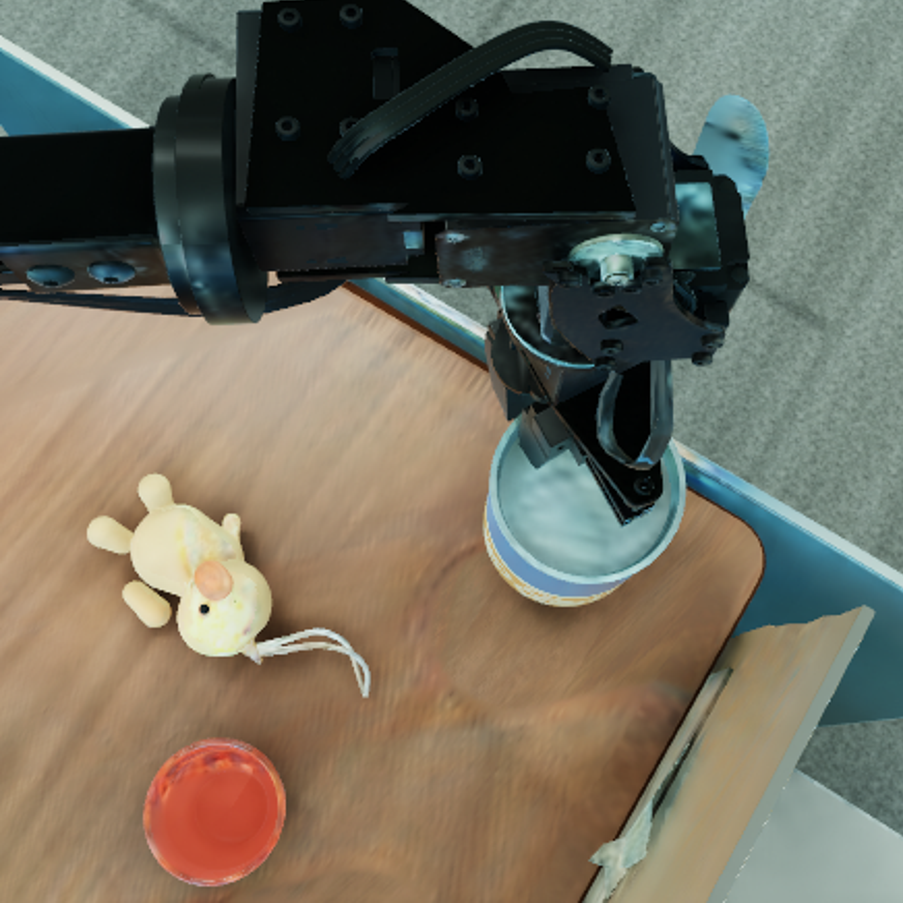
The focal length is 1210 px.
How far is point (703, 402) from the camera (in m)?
1.229
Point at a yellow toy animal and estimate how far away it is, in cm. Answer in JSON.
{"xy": [239, 614], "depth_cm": 43.2}
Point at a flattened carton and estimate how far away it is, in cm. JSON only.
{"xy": [721, 819], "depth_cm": 31.1}
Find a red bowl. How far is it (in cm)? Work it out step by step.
Location: (216, 843)
Opposite edges: (165, 762), (264, 861)
Size in the image = sqrt((264 - 165)^2 + (861 - 762)^2) = 140 px
Real size: about 4.7 cm
Distance from the camera = focal length * real size / size in the image = 1210 * 4.7 / 140 = 40.6 cm
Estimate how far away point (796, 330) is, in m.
1.258
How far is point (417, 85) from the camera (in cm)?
22.3
